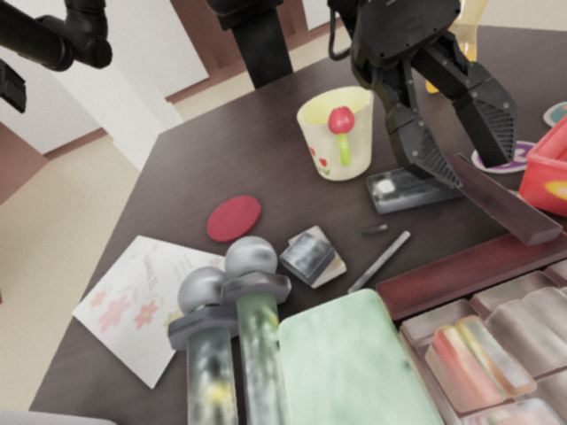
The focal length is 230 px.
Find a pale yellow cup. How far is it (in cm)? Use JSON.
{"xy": [341, 144], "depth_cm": 24.2}
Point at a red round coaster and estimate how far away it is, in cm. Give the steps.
Position in the image: (247, 207)
Endpoints: (213, 239), (254, 198)
Size in the image = sqrt((254 - 213)^2 + (239 - 198)^2) = 58 px
True size ≈ 8.8 cm
Depth = focal length * true size / size in the image = 230 * 8.8 / 58 = 34.9 cm
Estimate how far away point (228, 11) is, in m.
0.55
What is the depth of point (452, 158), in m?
0.24
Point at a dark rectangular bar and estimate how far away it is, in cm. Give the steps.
Position in the image: (513, 211)
Endpoints: (489, 214), (506, 189)
Size in the image = sqrt((506 - 489)^2 + (214 - 189)^2) = 30 px
True size ≈ 2.5 cm
Depth = focal length * true size / size in the image = 230 * 2.5 / 30 = 19.2 cm
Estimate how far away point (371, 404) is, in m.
0.14
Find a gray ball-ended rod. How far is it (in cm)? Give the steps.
Position in the image: (205, 323)
Endpoints: (171, 345), (231, 345)
Size in the image = 231 - 171 = 60 px
True size ≈ 5.4 cm
Depth = focal length * true size / size in the image = 230 * 5.4 / 60 = 20.7 cm
